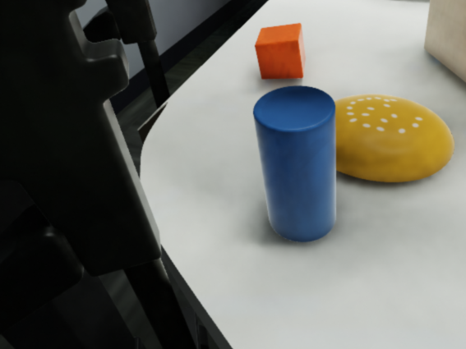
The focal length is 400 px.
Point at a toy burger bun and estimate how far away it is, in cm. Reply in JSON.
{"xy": [408, 152], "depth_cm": 18.0}
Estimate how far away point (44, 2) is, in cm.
8.5
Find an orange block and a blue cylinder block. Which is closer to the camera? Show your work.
Orange block: at (274, 57), depth ≈ 26.4 cm
Blue cylinder block: at (306, 195), depth ≈ 14.7 cm
Compare the depths: 14.7 < 26.4
Closer to the camera: blue cylinder block
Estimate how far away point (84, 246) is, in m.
0.126
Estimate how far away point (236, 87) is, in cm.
27.6
